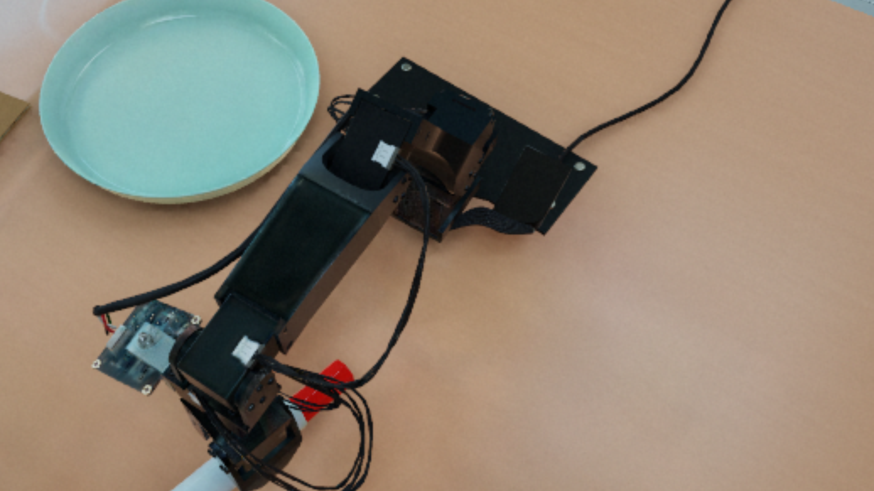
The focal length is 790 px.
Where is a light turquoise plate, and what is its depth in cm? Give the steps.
Location: (171, 124)
Opposite edges: (40, 95), (318, 95)
Size in pixels = 318 − 40 = 278 px
Physical size ≈ 18.3 cm
Distance = focal length × physical size ÷ size in pixels = 790 × 18.3 ÷ 278 = 52.0 cm
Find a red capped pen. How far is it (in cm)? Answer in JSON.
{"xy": [211, 486], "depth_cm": 36.2}
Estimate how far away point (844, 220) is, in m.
0.48
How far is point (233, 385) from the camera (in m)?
0.28
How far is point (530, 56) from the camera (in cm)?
55.7
